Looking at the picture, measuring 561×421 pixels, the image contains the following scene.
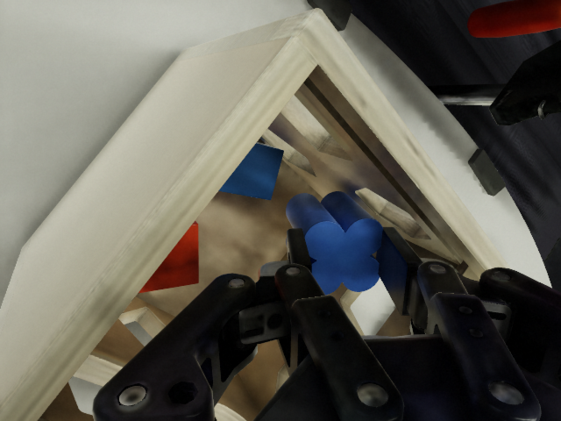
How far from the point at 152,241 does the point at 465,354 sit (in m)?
0.074

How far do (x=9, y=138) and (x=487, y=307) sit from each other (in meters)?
0.220

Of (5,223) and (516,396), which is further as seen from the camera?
(5,223)

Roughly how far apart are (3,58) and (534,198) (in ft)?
6.542

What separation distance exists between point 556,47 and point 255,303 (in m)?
0.260

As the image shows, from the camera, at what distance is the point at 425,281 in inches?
4.76

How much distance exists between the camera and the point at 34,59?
18.5 centimetres

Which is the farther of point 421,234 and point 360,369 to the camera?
point 421,234

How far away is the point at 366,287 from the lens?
174 millimetres

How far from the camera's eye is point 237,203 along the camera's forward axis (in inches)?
9.38

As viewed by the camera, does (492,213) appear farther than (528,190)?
No

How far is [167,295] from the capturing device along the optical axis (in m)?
0.235

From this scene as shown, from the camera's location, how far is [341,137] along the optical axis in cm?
13.1

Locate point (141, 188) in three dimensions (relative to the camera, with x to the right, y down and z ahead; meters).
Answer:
(-0.039, -0.006, 0.108)

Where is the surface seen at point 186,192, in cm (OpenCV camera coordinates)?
(-2.2, -0.4, 9.0)

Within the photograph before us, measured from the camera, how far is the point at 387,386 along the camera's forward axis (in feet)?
0.244

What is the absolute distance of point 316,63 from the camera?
0.314 ft
